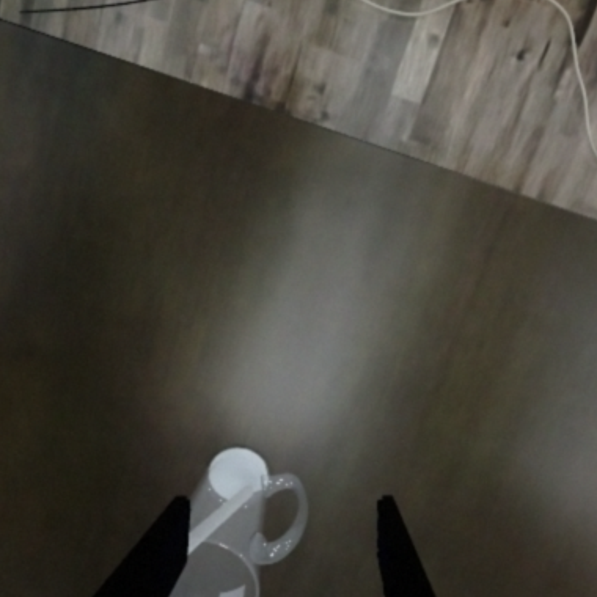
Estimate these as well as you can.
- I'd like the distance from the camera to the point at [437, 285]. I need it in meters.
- It's about 0.286 m away.
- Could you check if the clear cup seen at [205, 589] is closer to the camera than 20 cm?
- no
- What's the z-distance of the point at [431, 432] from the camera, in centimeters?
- Somewhere near 32.5 cm.
